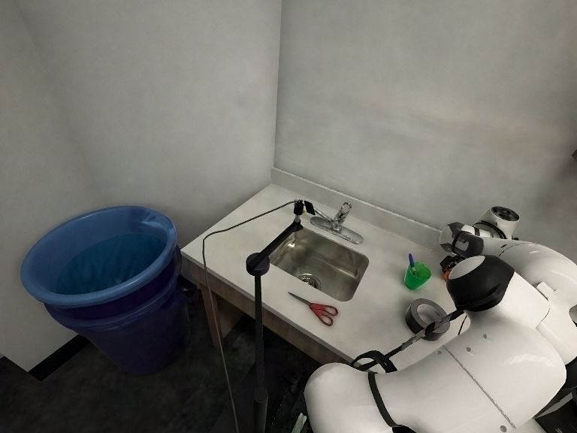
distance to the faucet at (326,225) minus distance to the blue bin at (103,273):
-6.9 inches
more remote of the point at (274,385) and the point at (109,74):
The point at (109,74)
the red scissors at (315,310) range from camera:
32.1 inches
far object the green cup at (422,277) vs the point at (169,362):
The point at (169,362)
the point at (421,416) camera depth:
12.8 inches
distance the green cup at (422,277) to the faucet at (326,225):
16.7 inches
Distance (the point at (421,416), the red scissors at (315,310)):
19.7 inches
